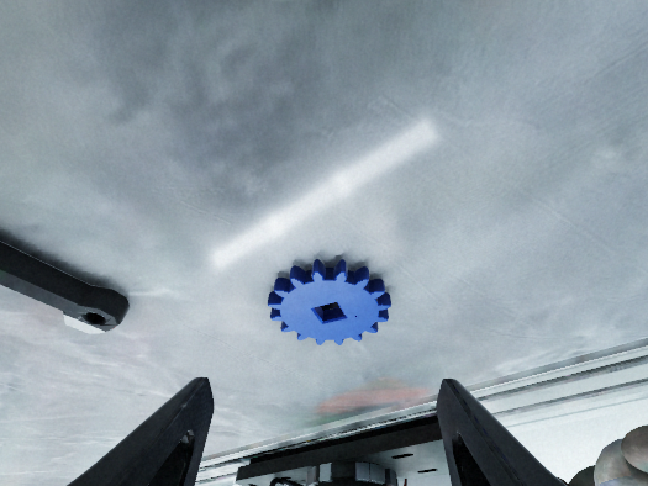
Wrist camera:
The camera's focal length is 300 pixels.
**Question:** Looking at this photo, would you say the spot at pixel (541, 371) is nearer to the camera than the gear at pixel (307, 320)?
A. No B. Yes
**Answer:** A

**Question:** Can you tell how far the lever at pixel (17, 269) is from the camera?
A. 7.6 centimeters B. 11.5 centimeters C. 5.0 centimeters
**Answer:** B

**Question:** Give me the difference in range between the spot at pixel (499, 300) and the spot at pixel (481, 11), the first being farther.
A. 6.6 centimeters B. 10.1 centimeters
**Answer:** A

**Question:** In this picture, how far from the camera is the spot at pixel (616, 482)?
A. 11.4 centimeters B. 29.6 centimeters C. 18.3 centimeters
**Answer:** C

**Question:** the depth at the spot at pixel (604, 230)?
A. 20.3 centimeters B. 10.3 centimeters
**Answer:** B

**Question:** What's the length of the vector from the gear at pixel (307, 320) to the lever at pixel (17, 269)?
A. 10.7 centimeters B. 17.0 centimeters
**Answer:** A

